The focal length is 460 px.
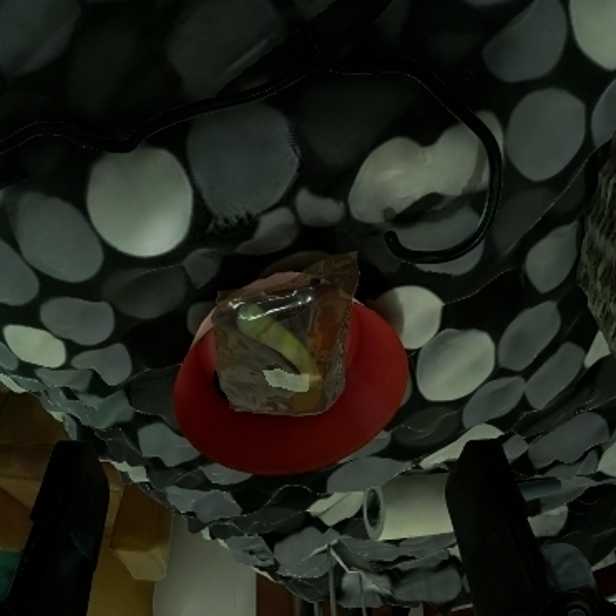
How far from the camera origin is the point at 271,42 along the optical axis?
5.34 inches

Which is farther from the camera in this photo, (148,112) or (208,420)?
(208,420)

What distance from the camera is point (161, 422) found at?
0.294 meters

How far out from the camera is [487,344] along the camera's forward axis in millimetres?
257

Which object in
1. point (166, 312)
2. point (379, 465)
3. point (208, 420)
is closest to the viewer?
point (166, 312)

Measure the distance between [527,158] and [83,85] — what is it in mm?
180

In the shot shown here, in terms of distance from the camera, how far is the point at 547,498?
1.584 ft

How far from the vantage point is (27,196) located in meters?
0.163

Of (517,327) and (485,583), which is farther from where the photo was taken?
(517,327)

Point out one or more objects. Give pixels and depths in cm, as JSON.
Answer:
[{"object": "polka dot duvet", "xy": [108, 402], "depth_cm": 28.3}, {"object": "clear plastic packet", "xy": [304, 324], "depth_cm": 17.0}]

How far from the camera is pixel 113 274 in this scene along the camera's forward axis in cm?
18.9

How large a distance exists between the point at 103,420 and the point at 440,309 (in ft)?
0.768

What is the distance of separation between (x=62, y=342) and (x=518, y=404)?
308 mm

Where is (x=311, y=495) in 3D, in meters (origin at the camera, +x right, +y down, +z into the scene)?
(0.006, 0.180, 0.416)

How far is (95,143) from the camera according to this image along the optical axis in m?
0.147

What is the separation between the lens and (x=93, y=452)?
0.280 feet

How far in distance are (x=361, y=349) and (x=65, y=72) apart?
0.689ft

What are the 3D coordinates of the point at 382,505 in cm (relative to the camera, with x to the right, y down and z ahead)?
(7.0, 17.6, 38.1)
